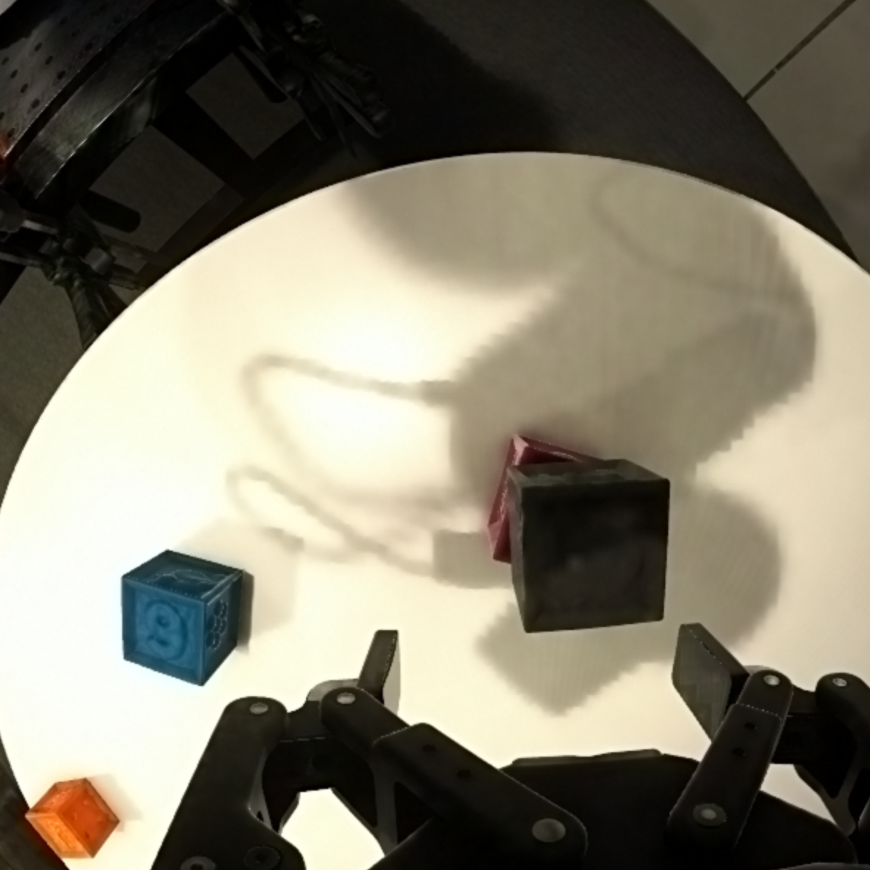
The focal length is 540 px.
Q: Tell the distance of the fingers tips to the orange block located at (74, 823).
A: 0.432 meters
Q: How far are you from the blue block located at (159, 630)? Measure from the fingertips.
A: 0.209 meters
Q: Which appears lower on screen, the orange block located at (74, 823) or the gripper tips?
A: the orange block located at (74, 823)
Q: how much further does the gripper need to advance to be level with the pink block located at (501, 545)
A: 0.075 meters
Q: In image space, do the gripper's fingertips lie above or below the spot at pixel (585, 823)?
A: above
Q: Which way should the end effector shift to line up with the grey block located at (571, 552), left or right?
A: right
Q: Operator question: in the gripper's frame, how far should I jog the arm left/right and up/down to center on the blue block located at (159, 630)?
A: 0.187 meters to the left, 0.047 meters down
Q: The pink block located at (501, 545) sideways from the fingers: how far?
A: 0.006 meters to the left
